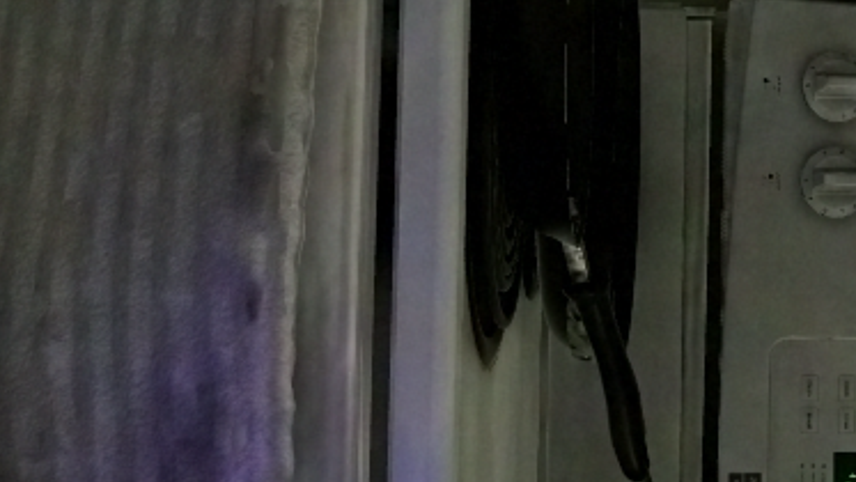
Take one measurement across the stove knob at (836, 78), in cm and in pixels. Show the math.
Real size ≈ 5.5 cm
Edge pixels: (836, 50), (836, 121)
Size in pixels = 121 - 50 = 71 px
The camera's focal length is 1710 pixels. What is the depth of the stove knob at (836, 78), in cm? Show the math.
Depth = focal length · real size / size in pixels = 1710 · 5.5 / 71 = 132.5 cm
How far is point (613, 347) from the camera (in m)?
0.994
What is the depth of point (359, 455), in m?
0.769
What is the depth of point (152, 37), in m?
0.738
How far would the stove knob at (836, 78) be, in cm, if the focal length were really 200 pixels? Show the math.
Depth = focal length · real size / size in pixels = 200 · 5.5 / 71 = 15.5 cm
